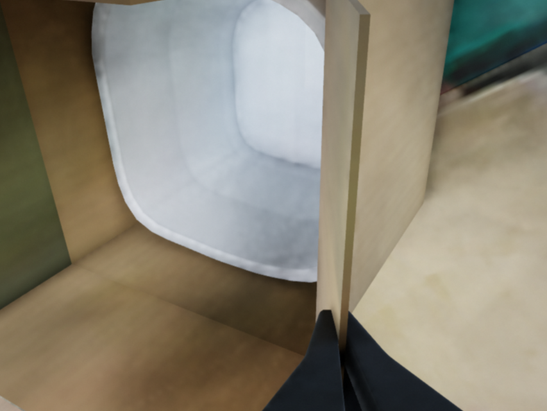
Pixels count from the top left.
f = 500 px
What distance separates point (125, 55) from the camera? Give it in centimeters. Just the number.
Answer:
31.1
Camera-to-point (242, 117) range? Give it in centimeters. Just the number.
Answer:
40.1
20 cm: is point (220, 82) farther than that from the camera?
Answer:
Yes.
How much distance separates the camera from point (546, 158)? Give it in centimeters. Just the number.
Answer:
33.5
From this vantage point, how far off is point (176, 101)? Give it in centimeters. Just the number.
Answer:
35.6
